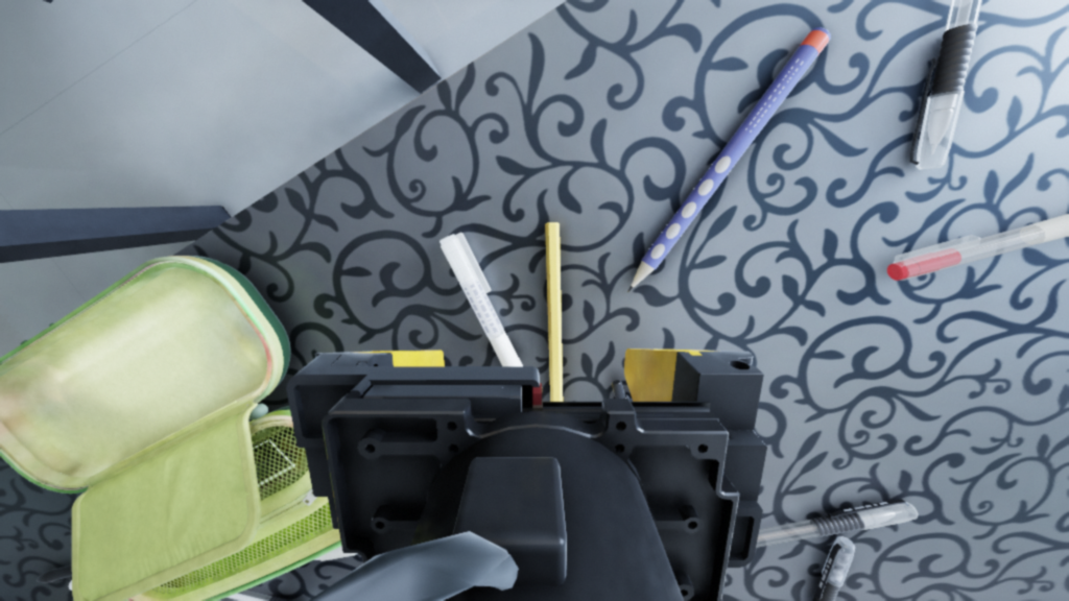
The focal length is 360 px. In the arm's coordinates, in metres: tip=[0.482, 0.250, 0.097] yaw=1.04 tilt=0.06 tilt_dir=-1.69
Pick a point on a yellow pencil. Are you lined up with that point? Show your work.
Yellow pencil: at (553, 260)
Going straight down, the gripper lands at: (539, 332)
Offset right in the picture: about 0.009 m
Offset up in the picture: about 0.048 m
Picture right, in the arm's axes = (cos(yaw), sin(yaw)) = (cos(1.04), sin(1.04)) = (0.506, 0.862)
Picture up, in the arm's axes = (-sin(yaw), cos(yaw)) = (-0.862, 0.506)
Move = offset right * picture right + offset up * picture up = 0.009 * (0.506, 0.862) + 0.048 * (-0.862, 0.506) = (-0.037, 0.032) m
Goal = tip + move = (0.482, 0.250) + (-0.037, 0.032) = (0.445, 0.282) m
Length of the move = sqrt((-0.037)^2 + 0.032^2) = 0.049 m
Lined up (within 0.02 m)? 0.049 >= 0.02, so no
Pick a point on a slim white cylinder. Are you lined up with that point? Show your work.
Slim white cylinder: at (462, 267)
Going straight down, the gripper lands at: (539, 332)
Offset right in the picture: about -0.044 m
Offset up in the picture: about 0.044 m
Picture right, in the arm's axes = (cos(yaw), sin(yaw)) = (cos(1.04), sin(1.04)) = (0.506, 0.862)
Picture up, in the arm's axes = (-sin(yaw), cos(yaw)) = (-0.862, 0.506)
Move = offset right * picture right + offset up * picture up = -0.044 * (0.506, 0.862) + 0.044 * (-0.862, 0.506) = (-0.060, -0.016) m
Goal = tip + move = (0.482, 0.250) + (-0.060, -0.016) = (0.422, 0.234) m
Length of the move = sqrt((-0.060)^2 + (-0.016)^2) = 0.062 m
Lined up (within 0.02 m)? 0.062 >= 0.02, so no
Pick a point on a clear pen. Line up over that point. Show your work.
Clear pen: at (961, 16)
Going straight down, the gripper lands at: (539, 332)
Offset right in the picture: about 0.196 m
Offset up in the picture: about 0.165 m
Picture right, in the arm's axes = (cos(yaw), sin(yaw)) = (cos(1.04), sin(1.04)) = (0.506, 0.862)
Picture up, in the arm's axes = (-sin(yaw), cos(yaw)) = (-0.862, 0.506)
Move = offset right * picture right + offset up * picture up = 0.196 * (0.506, 0.862) + 0.165 * (-0.862, 0.506) = (-0.043, 0.252) m
Goal = tip + move = (0.482, 0.250) + (-0.043, 0.252) = (0.439, 0.502) m
Length of the move = sqrt((-0.043)^2 + 0.252^2) = 0.256 m
Lined up already (within 0.02 m)? 0.256 >= 0.02, so no
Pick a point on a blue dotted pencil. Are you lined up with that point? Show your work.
Blue dotted pencil: at (805, 56)
Going straight down, the gripper lands at: (539, 332)
Offset right in the picture: about 0.129 m
Offset up in the picture: about 0.148 m
Picture right, in the arm's axes = (cos(yaw), sin(yaw)) = (cos(1.04), sin(1.04)) = (0.506, 0.862)
Picture up, in the arm's axes = (-sin(yaw), cos(yaw)) = (-0.862, 0.506)
Move = offset right * picture right + offset up * picture up = 0.129 * (0.506, 0.862) + 0.148 * (-0.862, 0.506) = (-0.062, 0.186) m
Goal = tip + move = (0.482, 0.250) + (-0.062, 0.186) = (0.420, 0.436) m
Length of the move = sqrt((-0.062)^2 + 0.186^2) = 0.196 m
Lined up (within 0.02 m)? 0.196 >= 0.02, so no
